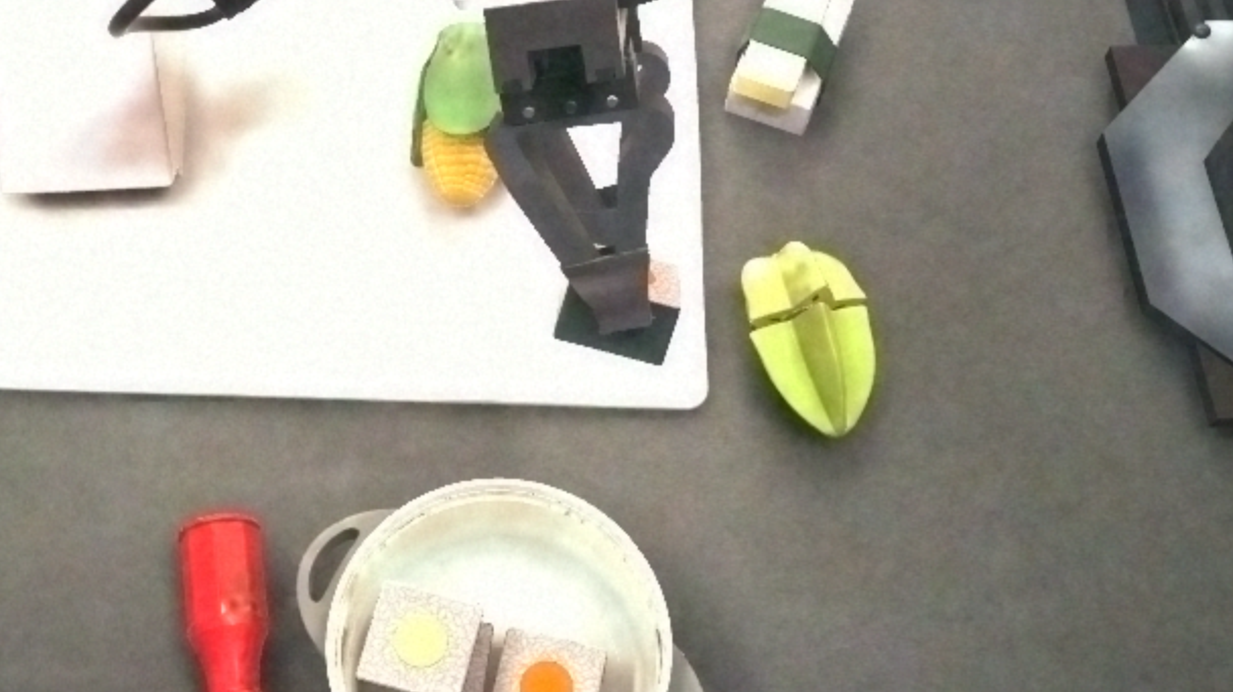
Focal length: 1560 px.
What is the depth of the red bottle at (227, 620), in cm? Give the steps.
Physical span ≈ 2.9 cm
Endpoints: (186, 624), (267, 617)
Span in the image = √((267 − 186)² + (624 − 617)²) = 81 px
Distance = focal length × physical span ÷ span in the image = 1560 × 2.9 ÷ 81 = 55.9 cm
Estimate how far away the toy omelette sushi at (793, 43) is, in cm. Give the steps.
Physical span ≈ 4.1 cm
Endpoints: (747, 27), (834, 57)
Span in the image = √((834 − 747)² + (57 − 27)²) = 92 px
Distance = focal length × physical span ÷ span in the image = 1560 × 4.1 ÷ 92 = 69.5 cm
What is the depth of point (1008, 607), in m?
0.59
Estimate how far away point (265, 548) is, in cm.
60.1
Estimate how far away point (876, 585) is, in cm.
59.3
